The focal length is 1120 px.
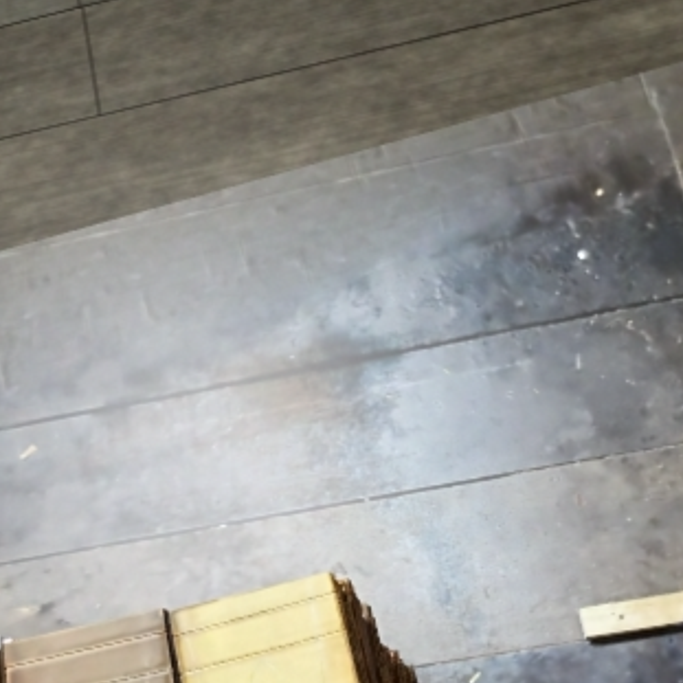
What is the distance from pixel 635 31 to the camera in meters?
1.397

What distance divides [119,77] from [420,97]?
1.311ft

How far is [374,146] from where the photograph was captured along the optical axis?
4.521ft

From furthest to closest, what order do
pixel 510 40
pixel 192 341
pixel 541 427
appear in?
pixel 510 40
pixel 192 341
pixel 541 427

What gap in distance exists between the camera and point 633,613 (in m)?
1.085

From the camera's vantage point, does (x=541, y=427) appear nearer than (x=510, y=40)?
Yes

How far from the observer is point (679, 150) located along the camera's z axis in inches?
51.89

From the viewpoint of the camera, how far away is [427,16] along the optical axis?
1.451 metres

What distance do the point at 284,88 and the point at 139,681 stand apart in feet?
2.890

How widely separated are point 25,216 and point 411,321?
0.516m

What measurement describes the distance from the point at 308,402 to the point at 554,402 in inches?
10.44

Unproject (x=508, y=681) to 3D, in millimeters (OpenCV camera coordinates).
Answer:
(162, 332, 1087)

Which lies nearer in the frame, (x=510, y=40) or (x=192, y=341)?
(x=192, y=341)

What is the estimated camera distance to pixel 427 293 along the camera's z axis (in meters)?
1.282

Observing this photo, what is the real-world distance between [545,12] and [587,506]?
637mm

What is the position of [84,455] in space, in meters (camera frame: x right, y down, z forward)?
(-0.292, 0.130, 1.251)

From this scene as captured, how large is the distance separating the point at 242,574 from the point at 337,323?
30.5 cm

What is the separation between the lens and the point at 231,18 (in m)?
1.495

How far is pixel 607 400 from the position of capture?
119.9 cm

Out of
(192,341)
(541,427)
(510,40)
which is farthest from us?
(510,40)

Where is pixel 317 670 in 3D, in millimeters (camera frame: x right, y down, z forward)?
(-16, 225, 752)

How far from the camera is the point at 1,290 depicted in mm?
1362
